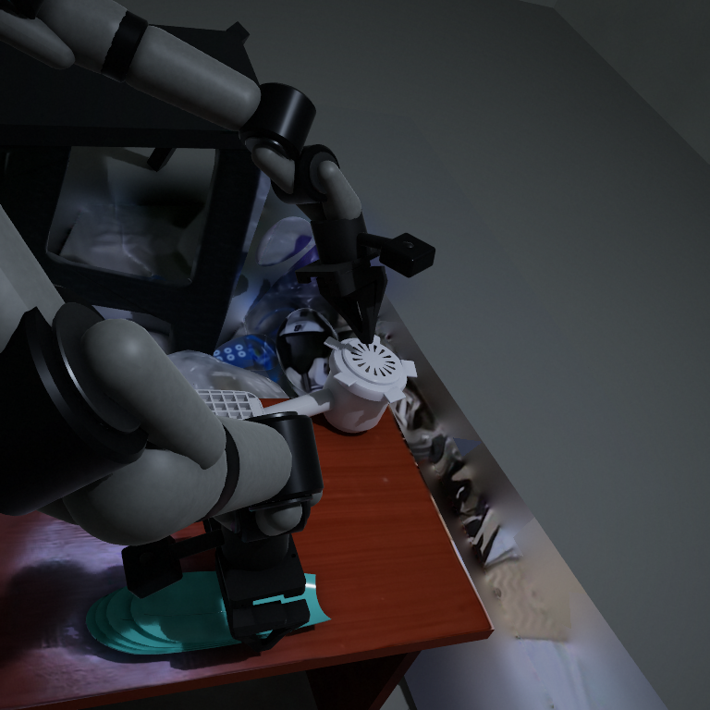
Measured from the camera, the teal fan blade at (104,603) is 34.0 inches away.
The estimated depth of pixel (287,485) from the camera is 26.7 inches.
In terms of distance to the camera, between pixel (133,383) and pixel (359,217) the larger belongs to pixel (359,217).
Of pixel (252,554) and pixel (378,689), the more distant from the viewpoint is pixel (378,689).
Of pixel (96,470) and pixel (140,562), the more distant from the viewpoint is pixel (140,562).
